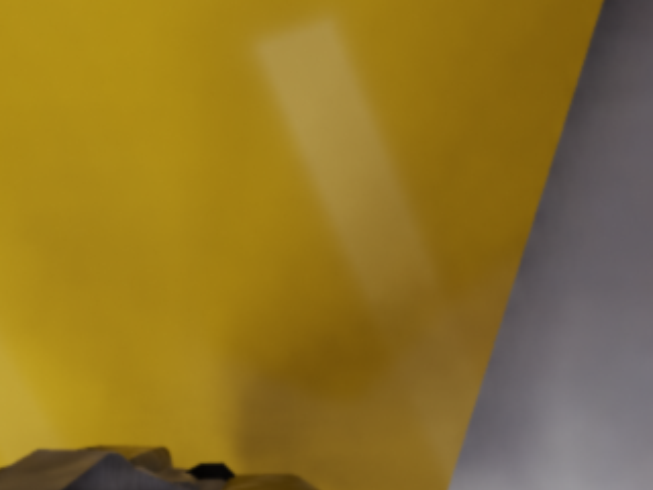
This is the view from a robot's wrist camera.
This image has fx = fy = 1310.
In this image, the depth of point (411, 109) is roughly 8.6 centimeters.
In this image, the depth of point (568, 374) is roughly 12.8 centimeters.
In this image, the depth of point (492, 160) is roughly 8.7 centimeters.
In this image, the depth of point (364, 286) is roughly 9.4 centimeters.
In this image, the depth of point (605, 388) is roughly 12.8 centimeters.
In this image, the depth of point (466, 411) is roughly 9.8 centimeters.
